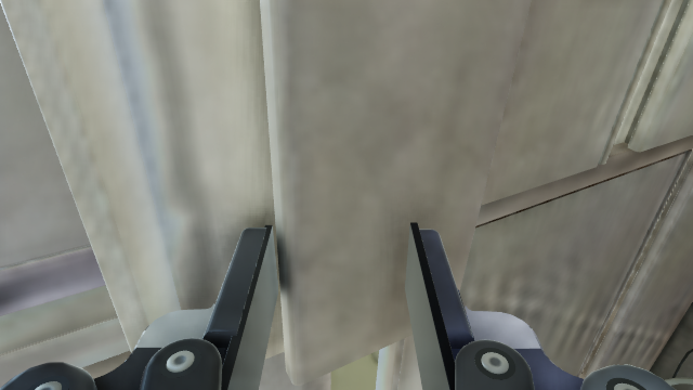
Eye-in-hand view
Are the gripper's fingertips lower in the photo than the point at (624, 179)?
yes
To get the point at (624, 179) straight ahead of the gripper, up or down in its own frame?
down
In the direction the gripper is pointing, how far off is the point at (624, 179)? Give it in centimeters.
18.1 cm
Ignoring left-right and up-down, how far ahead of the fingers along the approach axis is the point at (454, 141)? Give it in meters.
0.013 m
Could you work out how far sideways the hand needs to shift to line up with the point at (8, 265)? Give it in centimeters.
left 11.1 cm
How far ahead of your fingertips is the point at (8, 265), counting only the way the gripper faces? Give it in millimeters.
23 mm
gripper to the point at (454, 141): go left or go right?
right
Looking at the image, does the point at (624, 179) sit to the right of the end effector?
yes
